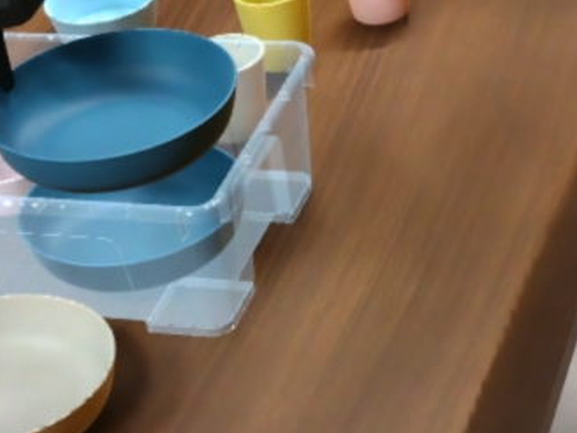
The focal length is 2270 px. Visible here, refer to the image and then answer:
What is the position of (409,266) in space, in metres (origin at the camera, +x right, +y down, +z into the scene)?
(0.103, 0.043, 1.932)

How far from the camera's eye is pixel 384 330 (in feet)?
6.11

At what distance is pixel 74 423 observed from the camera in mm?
1759

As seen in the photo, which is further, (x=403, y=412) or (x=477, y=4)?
(x=477, y=4)

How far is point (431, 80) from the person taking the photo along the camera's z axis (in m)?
2.19

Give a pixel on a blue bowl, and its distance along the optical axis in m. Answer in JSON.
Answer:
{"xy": [95, 136], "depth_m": 1.798}

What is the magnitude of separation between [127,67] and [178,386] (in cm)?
26.3

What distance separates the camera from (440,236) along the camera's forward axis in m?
1.96

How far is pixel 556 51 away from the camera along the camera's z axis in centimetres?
219.8

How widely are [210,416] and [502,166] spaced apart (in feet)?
1.33

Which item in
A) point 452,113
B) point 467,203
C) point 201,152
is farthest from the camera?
point 452,113

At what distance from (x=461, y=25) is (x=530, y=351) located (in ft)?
1.81

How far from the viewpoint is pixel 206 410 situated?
1806 mm

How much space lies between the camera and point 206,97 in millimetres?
1814

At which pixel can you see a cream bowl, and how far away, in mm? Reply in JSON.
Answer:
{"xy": [7, 409], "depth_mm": 1839}

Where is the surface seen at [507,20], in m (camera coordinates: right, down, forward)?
(0.218, -0.195, 2.265)

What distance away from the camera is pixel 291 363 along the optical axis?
1842mm

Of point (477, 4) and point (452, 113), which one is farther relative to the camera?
point (477, 4)

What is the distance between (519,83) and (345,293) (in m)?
0.35
